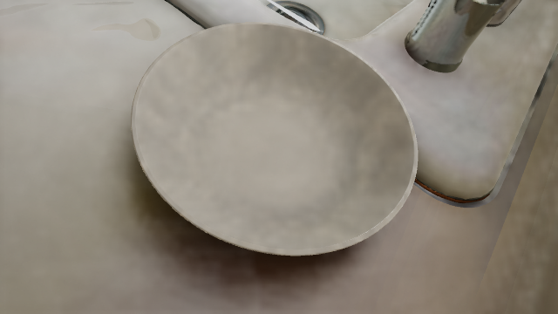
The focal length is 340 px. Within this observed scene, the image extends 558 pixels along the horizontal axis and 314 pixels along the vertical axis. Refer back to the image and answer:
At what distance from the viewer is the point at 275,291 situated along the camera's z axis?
0.15 meters

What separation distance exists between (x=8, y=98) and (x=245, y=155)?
0.13 m

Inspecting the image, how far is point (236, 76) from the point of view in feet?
0.66

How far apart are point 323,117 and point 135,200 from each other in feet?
0.38

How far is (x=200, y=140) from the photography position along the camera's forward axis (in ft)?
0.59

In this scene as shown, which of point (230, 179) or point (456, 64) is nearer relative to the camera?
point (230, 179)

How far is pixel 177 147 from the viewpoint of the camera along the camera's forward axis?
16.4 centimetres

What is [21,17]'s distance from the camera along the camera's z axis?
8.31 inches

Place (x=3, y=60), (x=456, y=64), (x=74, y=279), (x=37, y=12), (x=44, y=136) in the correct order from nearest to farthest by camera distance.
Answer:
(x=74, y=279)
(x=44, y=136)
(x=3, y=60)
(x=37, y=12)
(x=456, y=64)

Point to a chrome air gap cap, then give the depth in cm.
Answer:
(437,25), 23.1 cm

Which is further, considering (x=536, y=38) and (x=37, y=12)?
(x=536, y=38)

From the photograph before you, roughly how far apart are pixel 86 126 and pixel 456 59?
0.811ft

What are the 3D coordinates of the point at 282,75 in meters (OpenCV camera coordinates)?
(0.002, -0.050, 0.208)

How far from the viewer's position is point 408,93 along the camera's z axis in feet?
0.73

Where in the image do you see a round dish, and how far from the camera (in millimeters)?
(282, 137), 193 millimeters

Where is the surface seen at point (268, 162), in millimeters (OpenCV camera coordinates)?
(-5, 3, 182)

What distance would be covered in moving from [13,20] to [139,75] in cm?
8.8

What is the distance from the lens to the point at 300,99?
0.21 metres

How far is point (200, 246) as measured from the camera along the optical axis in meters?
0.16
